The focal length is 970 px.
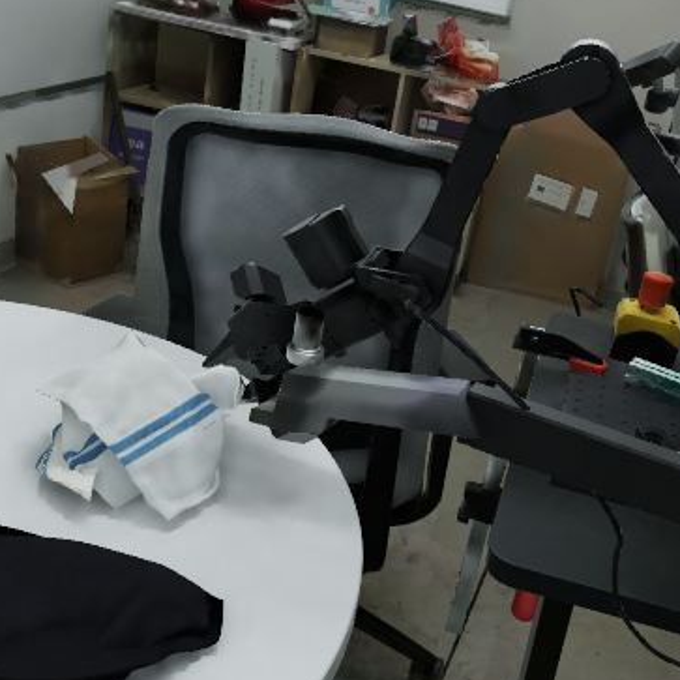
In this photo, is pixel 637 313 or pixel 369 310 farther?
pixel 637 313

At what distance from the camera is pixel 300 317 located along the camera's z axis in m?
0.513

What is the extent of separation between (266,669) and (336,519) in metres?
0.213

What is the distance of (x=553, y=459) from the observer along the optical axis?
0.486 m

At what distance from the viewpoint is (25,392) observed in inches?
42.77

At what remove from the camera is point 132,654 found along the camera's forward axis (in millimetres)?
705

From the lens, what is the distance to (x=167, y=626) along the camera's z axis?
0.745 meters

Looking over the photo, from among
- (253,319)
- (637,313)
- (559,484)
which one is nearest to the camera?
(559,484)

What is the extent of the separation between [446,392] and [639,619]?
0.325 meters

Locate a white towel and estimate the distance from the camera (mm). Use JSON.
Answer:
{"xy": [133, 426], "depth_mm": 924}

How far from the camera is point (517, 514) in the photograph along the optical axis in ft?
2.597

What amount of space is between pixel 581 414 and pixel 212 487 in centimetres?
36.6

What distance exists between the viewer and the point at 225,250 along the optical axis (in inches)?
53.99

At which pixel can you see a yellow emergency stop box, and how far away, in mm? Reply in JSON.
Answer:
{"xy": [641, 325], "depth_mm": 1117}

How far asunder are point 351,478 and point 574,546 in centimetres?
78.0

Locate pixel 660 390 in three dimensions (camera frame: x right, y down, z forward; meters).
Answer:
(0.348, 0.056, 1.020)

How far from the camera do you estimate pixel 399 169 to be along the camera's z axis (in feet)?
4.212

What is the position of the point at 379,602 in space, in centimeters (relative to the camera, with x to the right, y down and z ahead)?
(8.4, 52.2, 195.4)
